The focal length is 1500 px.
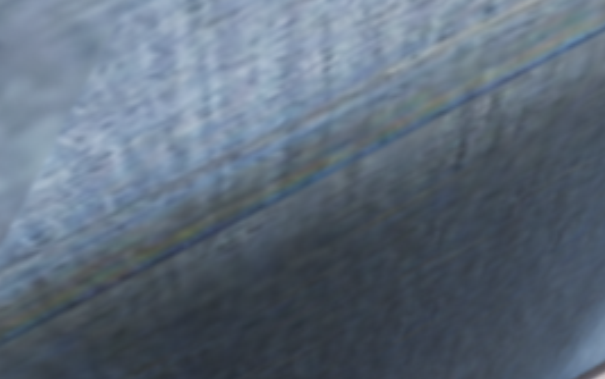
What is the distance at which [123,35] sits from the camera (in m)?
0.17

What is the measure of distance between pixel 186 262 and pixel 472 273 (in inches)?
5.65

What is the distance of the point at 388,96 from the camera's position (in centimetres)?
23.9

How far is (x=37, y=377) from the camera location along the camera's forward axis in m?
0.27

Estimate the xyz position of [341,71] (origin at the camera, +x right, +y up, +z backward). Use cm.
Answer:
(0.6, 1.7, -22.0)

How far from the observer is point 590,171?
1.172 ft

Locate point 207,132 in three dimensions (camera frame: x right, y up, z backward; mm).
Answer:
(-14, 8, -213)

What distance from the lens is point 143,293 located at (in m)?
0.26

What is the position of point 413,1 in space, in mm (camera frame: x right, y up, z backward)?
(16, 26, -211)

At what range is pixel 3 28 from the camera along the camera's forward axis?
159mm

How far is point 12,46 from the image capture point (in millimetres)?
163

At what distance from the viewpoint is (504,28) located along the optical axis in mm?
240

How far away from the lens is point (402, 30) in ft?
0.72
